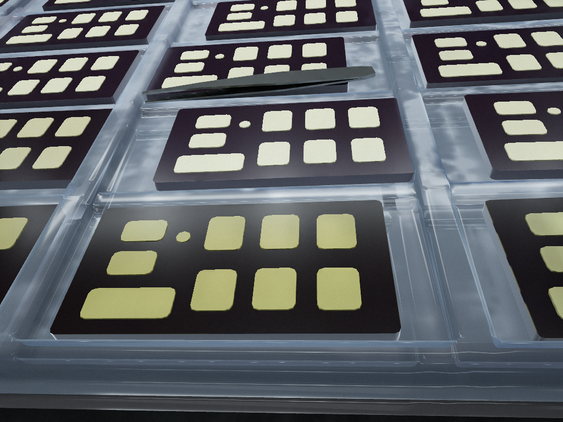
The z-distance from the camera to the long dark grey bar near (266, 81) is 22.3cm.
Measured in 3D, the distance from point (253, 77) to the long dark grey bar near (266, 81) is 0.8cm.
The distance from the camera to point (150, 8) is 32.1cm.
